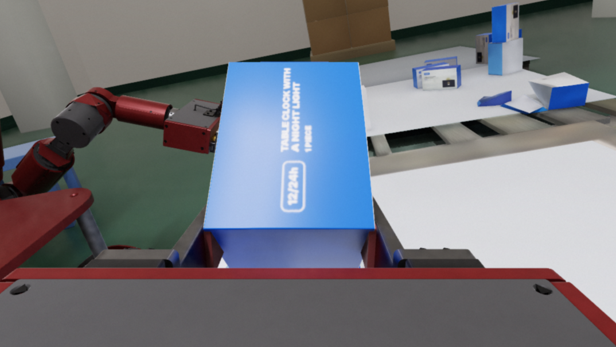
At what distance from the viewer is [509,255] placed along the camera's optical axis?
587mm

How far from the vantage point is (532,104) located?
123.2 centimetres

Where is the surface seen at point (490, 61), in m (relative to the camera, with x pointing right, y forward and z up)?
(0.897, 1.784, 0.550)

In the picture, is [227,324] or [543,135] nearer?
[227,324]

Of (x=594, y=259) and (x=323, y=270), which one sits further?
(x=594, y=259)

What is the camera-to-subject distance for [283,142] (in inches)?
6.73

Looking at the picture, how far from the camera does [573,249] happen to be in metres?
0.573

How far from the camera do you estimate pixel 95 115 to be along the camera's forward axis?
584 mm

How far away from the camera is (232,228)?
0.150 meters

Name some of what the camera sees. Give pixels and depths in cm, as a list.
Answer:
- standing box (502, 62): 172.2 cm
- product box (428, 76): 172.3 cm

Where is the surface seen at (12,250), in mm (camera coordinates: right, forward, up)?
(-300, 369, -77)

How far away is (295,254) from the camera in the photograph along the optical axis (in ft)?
0.591

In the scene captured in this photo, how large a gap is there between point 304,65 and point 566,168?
0.839 meters

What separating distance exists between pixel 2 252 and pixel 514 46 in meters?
1.981

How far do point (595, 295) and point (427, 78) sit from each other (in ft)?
4.594

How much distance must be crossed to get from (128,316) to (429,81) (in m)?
1.819

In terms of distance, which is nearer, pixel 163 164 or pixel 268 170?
pixel 268 170

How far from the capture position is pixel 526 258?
0.573m
